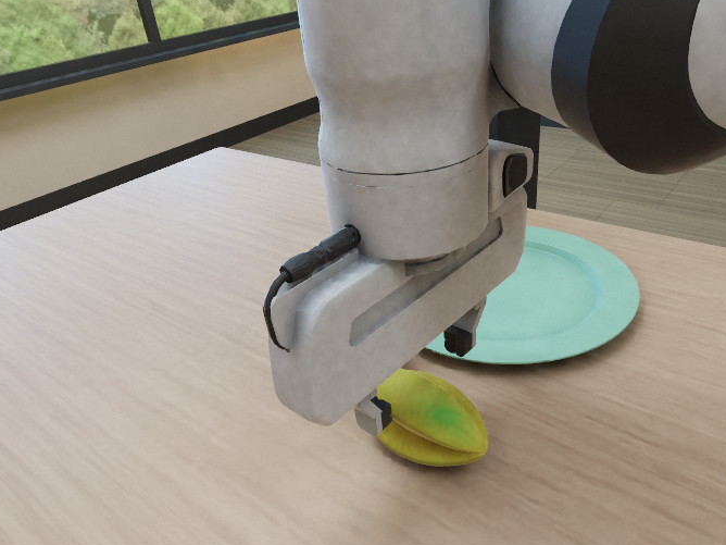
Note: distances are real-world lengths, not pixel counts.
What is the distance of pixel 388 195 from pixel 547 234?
15.90 inches

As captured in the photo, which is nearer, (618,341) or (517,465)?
(517,465)

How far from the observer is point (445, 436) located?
14.23 inches

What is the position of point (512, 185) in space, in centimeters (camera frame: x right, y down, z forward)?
(8.7, -5.1, 33.7)

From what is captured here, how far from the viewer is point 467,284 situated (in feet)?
1.19

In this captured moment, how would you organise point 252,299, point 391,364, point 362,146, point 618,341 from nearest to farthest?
point 362,146, point 391,364, point 618,341, point 252,299

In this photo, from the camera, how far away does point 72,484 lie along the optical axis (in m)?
0.41

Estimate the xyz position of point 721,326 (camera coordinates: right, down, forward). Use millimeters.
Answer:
(305, 46, 485)

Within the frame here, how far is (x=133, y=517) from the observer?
38.4cm

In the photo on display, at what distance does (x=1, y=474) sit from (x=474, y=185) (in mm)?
397

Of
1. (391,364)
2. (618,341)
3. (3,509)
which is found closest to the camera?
(391,364)

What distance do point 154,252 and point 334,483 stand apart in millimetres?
443

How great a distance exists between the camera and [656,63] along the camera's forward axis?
189 millimetres

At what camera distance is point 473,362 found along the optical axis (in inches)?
18.92

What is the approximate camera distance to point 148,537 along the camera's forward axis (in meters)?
0.37

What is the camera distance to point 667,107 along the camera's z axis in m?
0.20

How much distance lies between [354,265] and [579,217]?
81.49 inches

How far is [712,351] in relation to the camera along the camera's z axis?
1.508ft

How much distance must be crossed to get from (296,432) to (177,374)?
0.14 m

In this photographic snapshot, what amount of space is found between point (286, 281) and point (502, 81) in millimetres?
142

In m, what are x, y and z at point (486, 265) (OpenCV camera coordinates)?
(0.079, -0.004, 0.373)

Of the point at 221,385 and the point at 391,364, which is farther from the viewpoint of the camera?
the point at 221,385

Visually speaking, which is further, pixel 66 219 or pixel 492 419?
pixel 66 219
